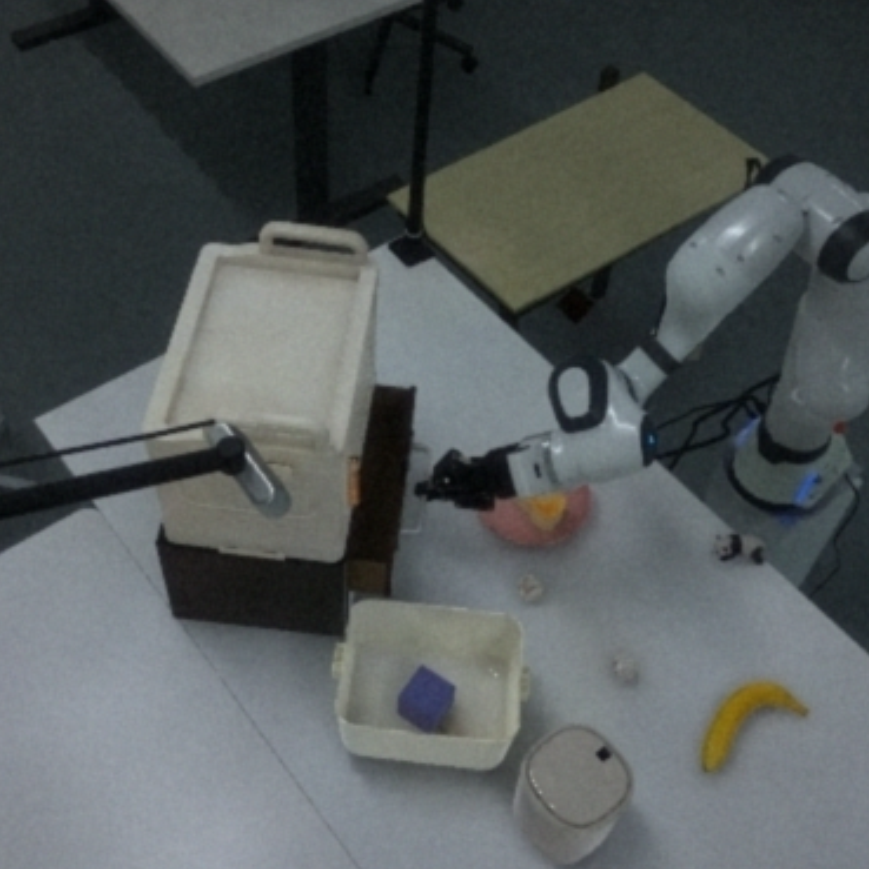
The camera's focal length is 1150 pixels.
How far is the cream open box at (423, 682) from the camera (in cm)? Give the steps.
Real size: about 26.2 cm
Edge pixels: (332, 672), (527, 695)
Apparent size = sqrt((527 - 332)^2 + (695 - 672)^2) = 196 px
Depth = focal length * real size / apparent size = 1150 * 26.2 / 196 = 153.7 cm
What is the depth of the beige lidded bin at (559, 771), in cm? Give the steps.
Real size: about 17.1 cm
Edge pixels: (522, 831), (618, 751)
Apparent size = sqrt((618 - 522)^2 + (831 - 751)^2) = 125 px
Depth = focal length * real size / apparent size = 1150 * 17.1 / 125 = 157.3 cm
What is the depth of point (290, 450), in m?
1.37
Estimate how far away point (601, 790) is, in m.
1.45
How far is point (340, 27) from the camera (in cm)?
278.9
